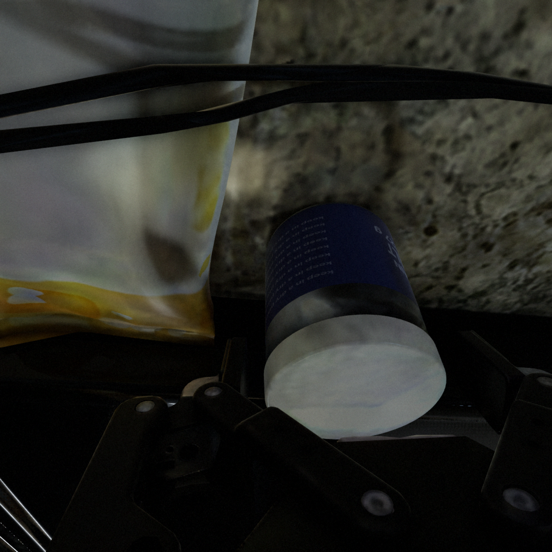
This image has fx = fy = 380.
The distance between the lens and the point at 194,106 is 100 millimetres.
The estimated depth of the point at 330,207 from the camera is 174 millimetres.
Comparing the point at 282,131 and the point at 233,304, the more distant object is the point at 233,304.
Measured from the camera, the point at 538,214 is 188 millimetres away.
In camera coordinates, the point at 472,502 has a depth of 76 millimetres.
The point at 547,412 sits 92 millimetres from the camera.
